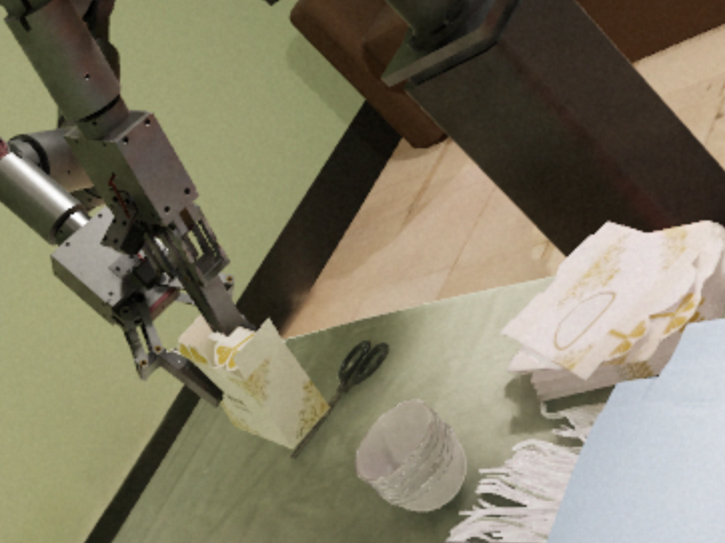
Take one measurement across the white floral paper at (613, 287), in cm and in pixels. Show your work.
True size ≈ 13.4 cm
Opposite edges: (544, 357), (662, 239)
Size in the image = √((662 - 544)² + (357 - 239)²) = 167 px
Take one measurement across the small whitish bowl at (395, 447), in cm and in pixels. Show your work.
True size ≈ 8.0 cm
Opposite edges: (360, 476), (428, 408)
Size in the image = √((428 - 360)² + (476 - 408)²) = 96 px
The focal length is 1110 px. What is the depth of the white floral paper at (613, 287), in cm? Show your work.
Depth = focal length · true size / size in the image = 1110 · 13.4 / 167 = 89.1 cm
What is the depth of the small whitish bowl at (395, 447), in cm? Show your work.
Depth = focal length · true size / size in the image = 1110 · 8.0 / 96 = 92.5 cm
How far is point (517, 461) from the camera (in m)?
0.89
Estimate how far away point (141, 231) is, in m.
0.88
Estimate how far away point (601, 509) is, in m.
0.65
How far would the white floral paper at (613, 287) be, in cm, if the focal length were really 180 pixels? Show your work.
Depth = focal length · true size / size in the image = 180 · 13.4 / 167 = 14.4 cm
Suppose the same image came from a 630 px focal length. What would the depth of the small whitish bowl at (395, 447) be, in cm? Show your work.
Depth = focal length · true size / size in the image = 630 · 8.0 / 96 = 52.5 cm
